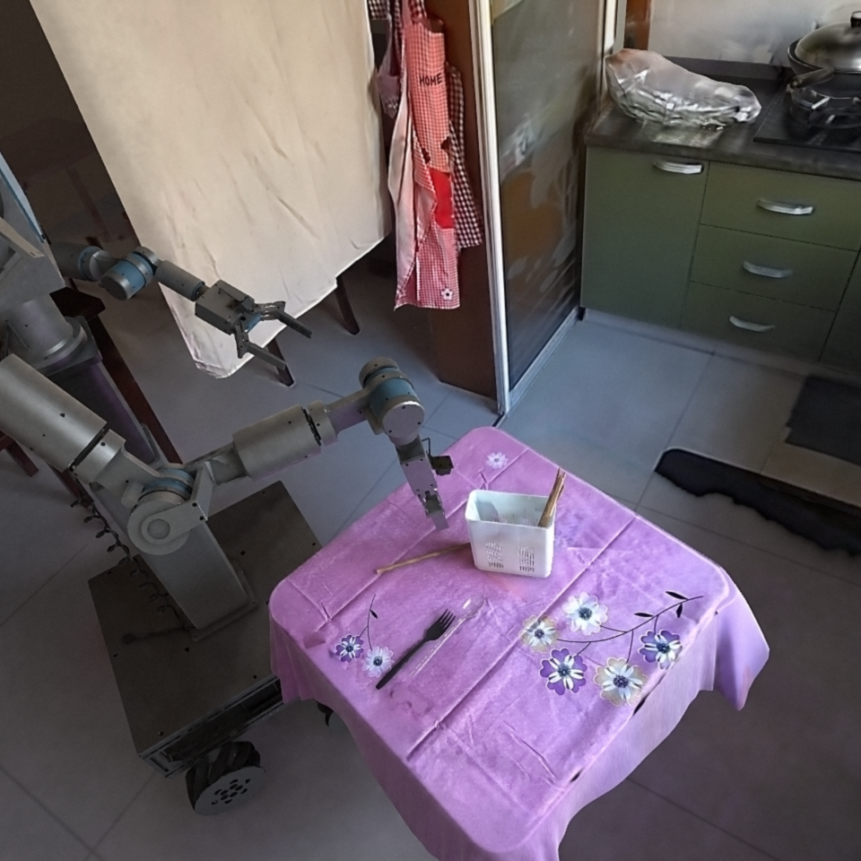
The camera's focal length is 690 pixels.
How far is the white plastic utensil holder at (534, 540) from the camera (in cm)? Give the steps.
Physical size ~ 14.4 cm
Edges: (468, 529), (553, 537)
Size in the image = sqrt((553 - 468)**2 + (537 - 529)**2) = 85 px
Depth = focal length * physical size / size in the image = 690 * 14.4 / 85 = 116.9 cm
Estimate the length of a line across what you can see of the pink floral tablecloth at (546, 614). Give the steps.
Physical size ~ 66.3 cm
Edges: (366, 764), (655, 525)
Size in the image = sqrt((655 - 366)**2 + (764 - 525)**2) = 375 px
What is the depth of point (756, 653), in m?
1.307
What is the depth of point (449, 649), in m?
1.172
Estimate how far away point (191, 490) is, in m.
0.825
